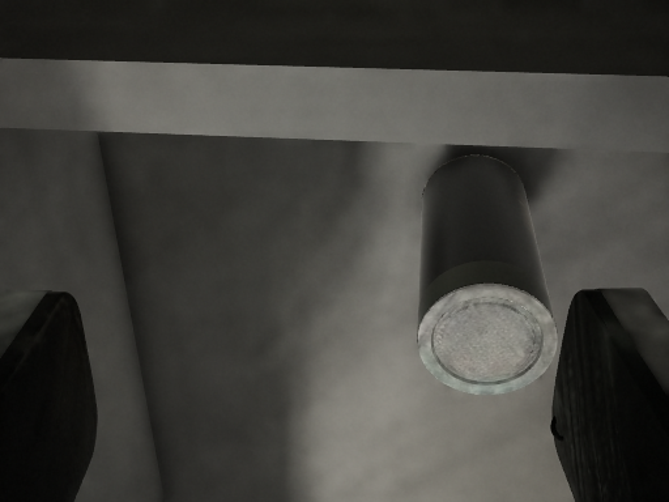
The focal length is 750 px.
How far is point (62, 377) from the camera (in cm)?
7.6
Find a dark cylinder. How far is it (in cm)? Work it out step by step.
Location: (465, 224)
Opposite edges: (420, 233), (531, 223)
Size in the image = sqrt((531 - 420)^2 + (233 - 223)^2) = 111 px
Real size: about 3.7 cm
Depth = focal length * real size / size in the image = 750 * 3.7 / 111 = 25.0 cm
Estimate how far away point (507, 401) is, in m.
0.35
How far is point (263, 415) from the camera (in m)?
0.37
